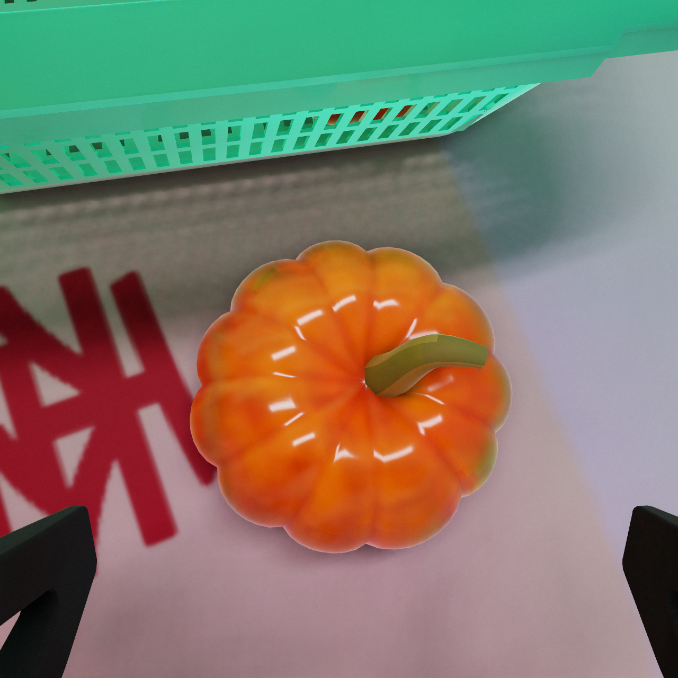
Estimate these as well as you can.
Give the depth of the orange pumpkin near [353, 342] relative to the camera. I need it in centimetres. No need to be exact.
15 centimeters
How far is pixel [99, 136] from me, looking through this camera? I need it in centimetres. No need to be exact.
16 centimeters
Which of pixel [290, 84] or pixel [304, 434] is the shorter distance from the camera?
pixel [290, 84]
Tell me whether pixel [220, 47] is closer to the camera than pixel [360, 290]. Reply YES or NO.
YES
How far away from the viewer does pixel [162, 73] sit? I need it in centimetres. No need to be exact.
10 centimeters
